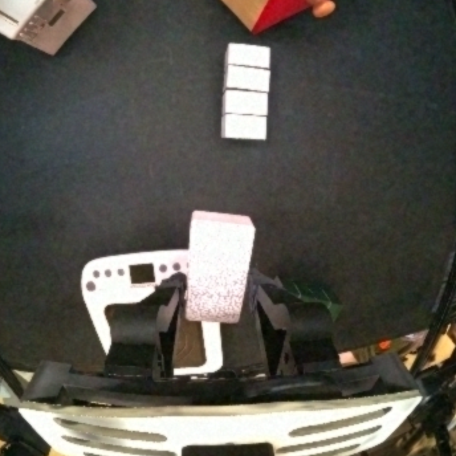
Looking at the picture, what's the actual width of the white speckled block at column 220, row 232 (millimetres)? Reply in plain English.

About 36 millimeters.

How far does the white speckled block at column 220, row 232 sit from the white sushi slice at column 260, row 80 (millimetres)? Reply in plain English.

Straight line: 151 millimeters.

